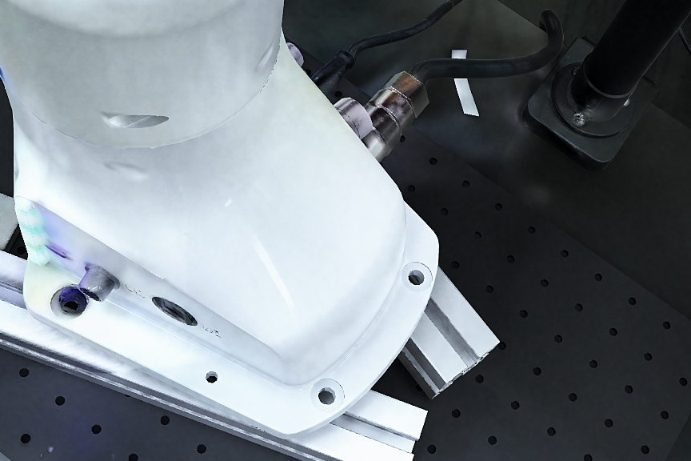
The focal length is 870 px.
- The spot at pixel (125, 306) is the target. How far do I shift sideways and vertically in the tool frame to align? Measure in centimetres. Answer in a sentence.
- You'd move 11.9 cm left and 5.0 cm down.
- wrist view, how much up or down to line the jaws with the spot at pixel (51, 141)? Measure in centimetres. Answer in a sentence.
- Shift 3.2 cm up to line up.
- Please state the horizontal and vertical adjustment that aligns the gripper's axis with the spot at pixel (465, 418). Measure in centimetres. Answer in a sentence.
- Shift 5.6 cm right and 12.8 cm down.
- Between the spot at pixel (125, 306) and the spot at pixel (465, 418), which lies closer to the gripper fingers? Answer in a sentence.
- The spot at pixel (125, 306) sits closer.
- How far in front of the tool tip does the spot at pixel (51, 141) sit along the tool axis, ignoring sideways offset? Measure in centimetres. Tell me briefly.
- 23.2 cm more.
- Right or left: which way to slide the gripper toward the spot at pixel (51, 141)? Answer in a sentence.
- I'm going with left.
